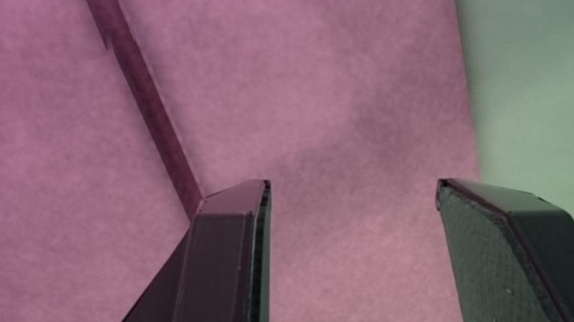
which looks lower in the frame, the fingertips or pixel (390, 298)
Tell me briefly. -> Pixel (390, 298) is lower in the frame.
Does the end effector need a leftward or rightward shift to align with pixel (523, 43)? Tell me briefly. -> My answer: right.
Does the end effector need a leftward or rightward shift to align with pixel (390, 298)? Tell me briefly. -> My answer: right.
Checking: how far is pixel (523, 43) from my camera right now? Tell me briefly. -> Depth: 0.198 m.
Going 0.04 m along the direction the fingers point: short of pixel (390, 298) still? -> Yep
